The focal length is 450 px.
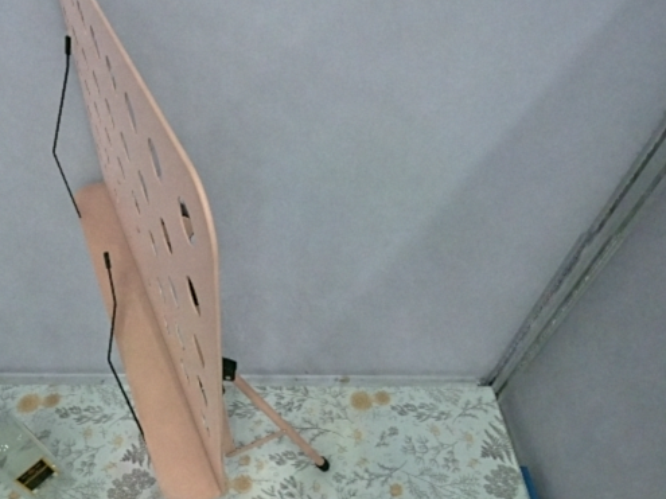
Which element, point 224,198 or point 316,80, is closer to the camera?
point 316,80

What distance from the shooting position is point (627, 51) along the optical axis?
0.481m

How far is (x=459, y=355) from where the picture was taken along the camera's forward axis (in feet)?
2.770

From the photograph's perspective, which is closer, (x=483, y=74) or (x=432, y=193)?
(x=483, y=74)

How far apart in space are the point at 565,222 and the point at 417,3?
35.5cm

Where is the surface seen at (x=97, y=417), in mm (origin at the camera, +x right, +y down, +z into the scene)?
(-425, 303, 750)

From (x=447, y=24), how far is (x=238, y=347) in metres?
0.581

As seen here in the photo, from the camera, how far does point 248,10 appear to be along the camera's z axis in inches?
16.63

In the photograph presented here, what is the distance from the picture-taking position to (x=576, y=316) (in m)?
0.706

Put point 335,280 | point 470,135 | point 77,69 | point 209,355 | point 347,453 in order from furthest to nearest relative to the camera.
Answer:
point 347,453 > point 335,280 > point 470,135 > point 77,69 > point 209,355

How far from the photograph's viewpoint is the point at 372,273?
675 mm

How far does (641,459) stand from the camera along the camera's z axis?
1.859 ft

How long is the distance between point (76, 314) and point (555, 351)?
2.567 feet

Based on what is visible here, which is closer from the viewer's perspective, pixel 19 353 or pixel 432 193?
pixel 432 193

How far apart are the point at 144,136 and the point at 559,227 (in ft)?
1.911

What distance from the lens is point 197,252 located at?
161 millimetres

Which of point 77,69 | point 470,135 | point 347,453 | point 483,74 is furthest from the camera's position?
point 347,453

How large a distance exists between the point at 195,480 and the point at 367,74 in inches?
15.81

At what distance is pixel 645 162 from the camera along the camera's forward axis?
555 millimetres

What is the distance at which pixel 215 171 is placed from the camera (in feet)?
1.752

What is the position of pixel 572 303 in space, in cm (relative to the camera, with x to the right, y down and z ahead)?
(34.7, 8.3, 69.4)

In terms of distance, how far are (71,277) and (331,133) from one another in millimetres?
441

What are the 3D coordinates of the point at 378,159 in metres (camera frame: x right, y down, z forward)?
(0.050, -0.102, 0.541)
